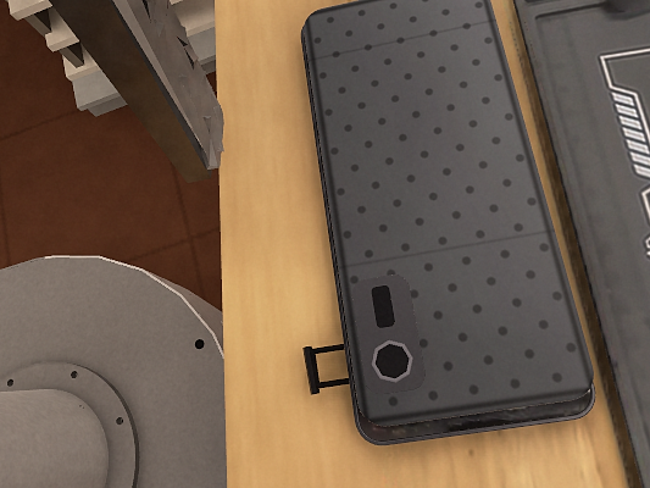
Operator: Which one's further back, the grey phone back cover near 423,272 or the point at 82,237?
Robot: the point at 82,237
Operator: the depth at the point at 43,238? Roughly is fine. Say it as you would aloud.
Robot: one hundred fourteen centimetres
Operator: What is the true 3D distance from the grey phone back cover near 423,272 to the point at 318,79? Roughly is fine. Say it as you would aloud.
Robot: eight centimetres
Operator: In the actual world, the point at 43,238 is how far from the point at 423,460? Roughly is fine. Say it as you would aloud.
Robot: one hundred seventeen centimetres
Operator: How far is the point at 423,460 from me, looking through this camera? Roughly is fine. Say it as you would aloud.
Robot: seventeen centimetres
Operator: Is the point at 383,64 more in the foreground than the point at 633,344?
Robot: no
